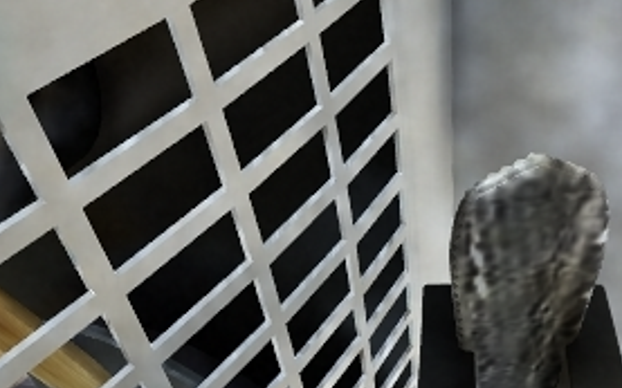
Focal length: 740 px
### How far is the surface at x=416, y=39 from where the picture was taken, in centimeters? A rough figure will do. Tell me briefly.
Somewhere near 13 cm.

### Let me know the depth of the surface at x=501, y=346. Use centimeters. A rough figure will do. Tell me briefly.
I'd estimate 9 cm.

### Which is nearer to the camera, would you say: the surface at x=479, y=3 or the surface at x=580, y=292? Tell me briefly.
Closer: the surface at x=580, y=292

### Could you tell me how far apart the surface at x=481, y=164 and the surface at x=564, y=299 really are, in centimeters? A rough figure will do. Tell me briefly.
Around 7 cm, point to point.

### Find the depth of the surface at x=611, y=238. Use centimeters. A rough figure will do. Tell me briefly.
The surface at x=611, y=238 sits about 14 cm away.

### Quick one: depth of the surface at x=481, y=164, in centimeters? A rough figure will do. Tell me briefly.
Depth: 15 cm.

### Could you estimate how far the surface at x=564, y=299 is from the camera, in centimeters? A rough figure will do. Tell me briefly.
9 cm from the camera.

